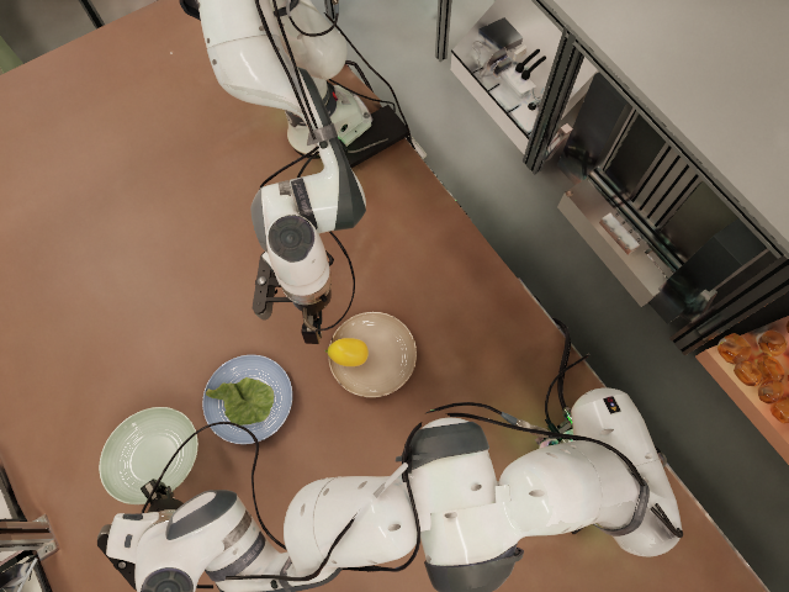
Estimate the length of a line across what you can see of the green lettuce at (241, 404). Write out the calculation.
Physical size ≈ 9.7 cm
Edge pixels: (237, 382), (246, 424)
Apparent size = √((246 - 237)² + (424 - 382)²) = 43 px
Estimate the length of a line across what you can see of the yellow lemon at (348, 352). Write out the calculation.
Physical size ≈ 9.6 cm
Edge pixels: (325, 352), (368, 352)
Apparent size = 368 - 325 = 43 px
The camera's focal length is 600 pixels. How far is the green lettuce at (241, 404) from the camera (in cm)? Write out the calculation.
Depth = focal length · physical size / apparent size = 600 · 9.7 / 43 = 135.3 cm
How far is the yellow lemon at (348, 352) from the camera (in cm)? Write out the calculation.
Depth = focal length · physical size / apparent size = 600 · 9.6 / 43 = 134.0 cm
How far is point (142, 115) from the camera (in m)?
1.643
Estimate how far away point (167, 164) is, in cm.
158.4
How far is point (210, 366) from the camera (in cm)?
138.4
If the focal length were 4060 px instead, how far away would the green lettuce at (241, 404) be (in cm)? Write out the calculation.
Depth = focal length · physical size / apparent size = 4060 · 9.7 / 43 = 915.9 cm
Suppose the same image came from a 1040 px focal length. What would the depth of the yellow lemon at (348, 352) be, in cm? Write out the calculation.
Depth = focal length · physical size / apparent size = 1040 · 9.6 / 43 = 232.2 cm
